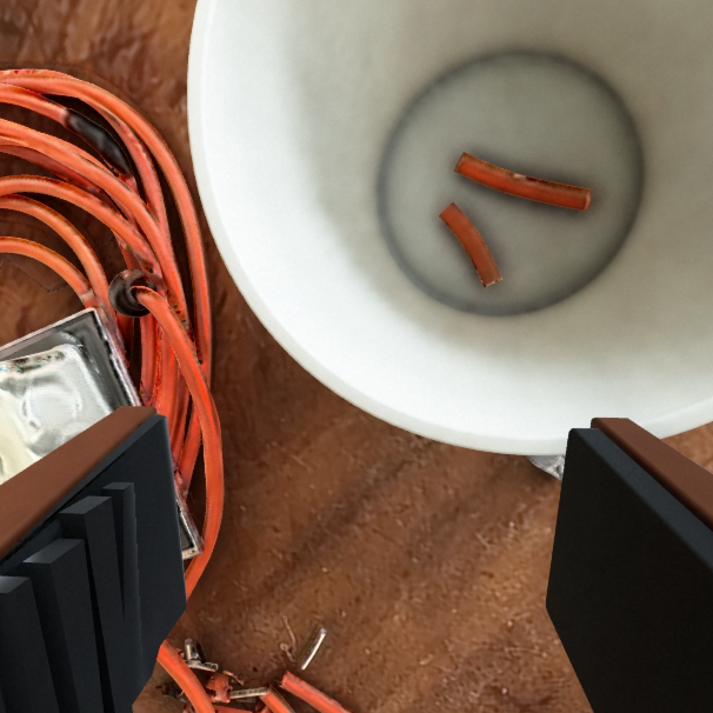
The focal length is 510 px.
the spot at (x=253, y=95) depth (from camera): 12.0 centimetres
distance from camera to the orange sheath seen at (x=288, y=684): 25.8 centimetres
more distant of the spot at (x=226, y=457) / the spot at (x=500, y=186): The spot at (x=226, y=457)
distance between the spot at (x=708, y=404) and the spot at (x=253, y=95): 11.5 centimetres
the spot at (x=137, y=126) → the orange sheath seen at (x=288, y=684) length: 27.8 centimetres
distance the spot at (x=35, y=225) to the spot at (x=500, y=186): 22.7 centimetres
